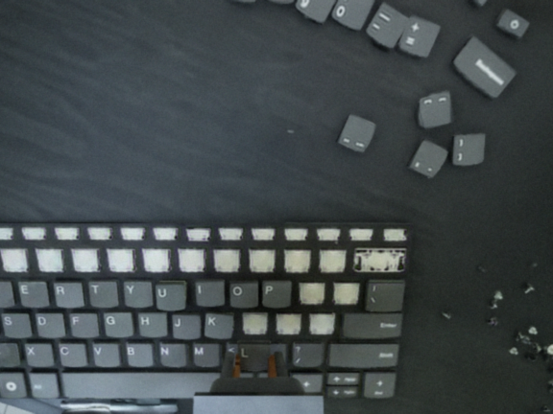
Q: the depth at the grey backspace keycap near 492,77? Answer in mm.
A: Around 153 mm.
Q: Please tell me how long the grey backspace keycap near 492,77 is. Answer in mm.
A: About 29 mm.
